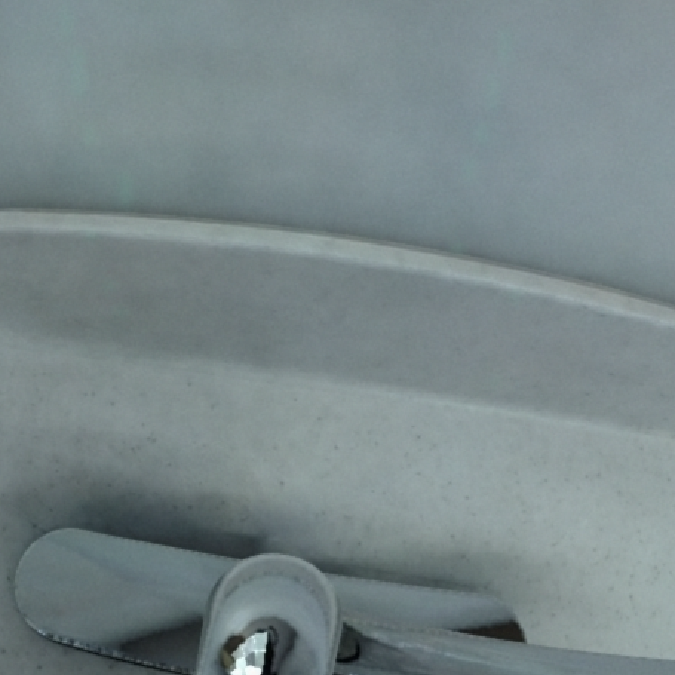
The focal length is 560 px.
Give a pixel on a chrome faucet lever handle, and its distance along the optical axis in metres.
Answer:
[273, 617], 0.146 metres

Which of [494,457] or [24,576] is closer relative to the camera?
[24,576]

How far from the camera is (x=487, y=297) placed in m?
0.24

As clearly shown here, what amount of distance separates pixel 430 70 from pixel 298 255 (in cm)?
9.6

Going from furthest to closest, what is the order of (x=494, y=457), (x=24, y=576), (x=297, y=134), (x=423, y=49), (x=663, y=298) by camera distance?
(x=494, y=457) > (x=663, y=298) > (x=24, y=576) > (x=297, y=134) > (x=423, y=49)

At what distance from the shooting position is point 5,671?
201 millimetres

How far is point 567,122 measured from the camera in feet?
0.60

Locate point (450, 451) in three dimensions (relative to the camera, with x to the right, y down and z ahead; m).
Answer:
(0.062, 0.061, 0.299)

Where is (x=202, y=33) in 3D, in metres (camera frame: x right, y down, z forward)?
(-0.041, -0.103, 0.166)

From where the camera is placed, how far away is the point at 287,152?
20.7 centimetres

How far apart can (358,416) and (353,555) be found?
0.08 metres

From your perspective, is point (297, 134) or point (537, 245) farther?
point (537, 245)

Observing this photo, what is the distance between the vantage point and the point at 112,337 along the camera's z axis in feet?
0.98

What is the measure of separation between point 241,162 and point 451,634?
19.2 cm

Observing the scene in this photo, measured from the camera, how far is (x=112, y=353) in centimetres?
30.8

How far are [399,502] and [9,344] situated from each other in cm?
25.0

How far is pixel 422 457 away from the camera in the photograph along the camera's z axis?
0.29 m

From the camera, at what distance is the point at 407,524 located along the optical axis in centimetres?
27.3
